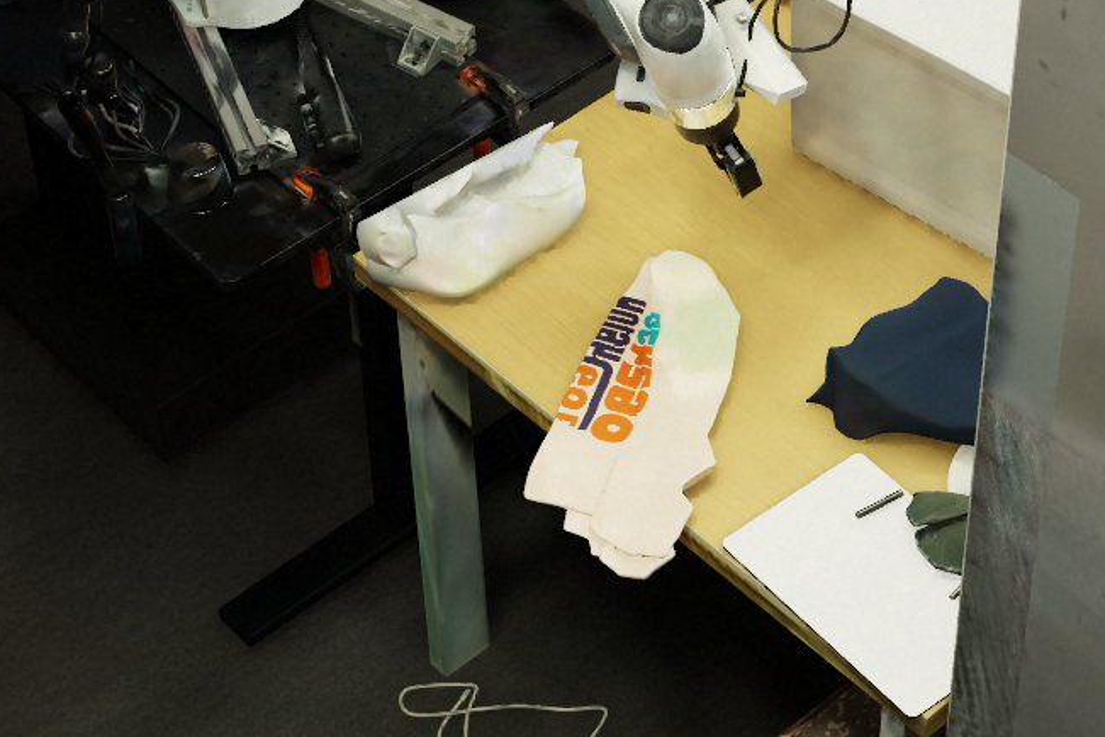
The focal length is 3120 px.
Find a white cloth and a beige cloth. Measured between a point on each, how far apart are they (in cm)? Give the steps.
White cloth: at (508, 197), depth ≈ 363.3 cm
Beige cloth: at (628, 462), depth ≈ 337.1 cm
Difference across the image ≈ 32.8 cm
Depth difference = 363.3 − 337.1 = 26.2 cm
Total distance = √(difference across the image² + depth difference²) = √(32.8² + 26.2²) = 42.0 cm
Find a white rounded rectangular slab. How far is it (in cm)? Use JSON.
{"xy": [841, 578], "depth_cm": 326.9}
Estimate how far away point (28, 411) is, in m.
4.441
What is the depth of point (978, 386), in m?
3.354
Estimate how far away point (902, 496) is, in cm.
334.1
